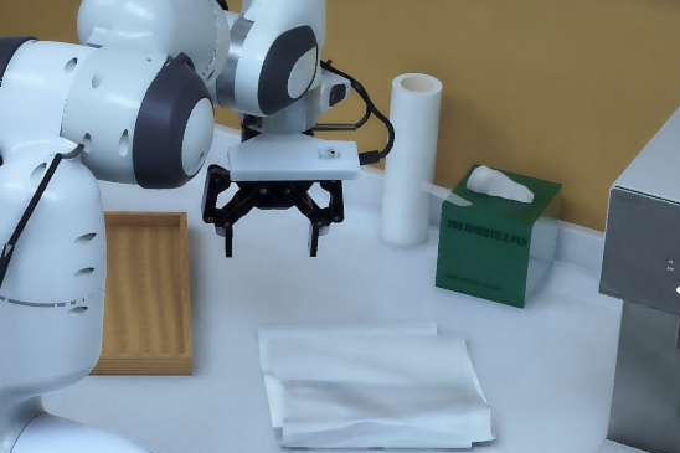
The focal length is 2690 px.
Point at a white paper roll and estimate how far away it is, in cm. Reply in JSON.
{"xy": [405, 117], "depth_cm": 324.1}
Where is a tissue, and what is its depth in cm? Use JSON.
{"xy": [488, 185], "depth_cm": 322.2}
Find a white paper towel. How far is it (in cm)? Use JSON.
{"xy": [310, 391], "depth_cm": 303.4}
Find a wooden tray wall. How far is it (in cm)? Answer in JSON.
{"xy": [116, 219], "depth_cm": 331.0}
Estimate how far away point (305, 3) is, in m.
2.691
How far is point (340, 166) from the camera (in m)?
2.738
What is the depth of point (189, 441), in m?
2.955
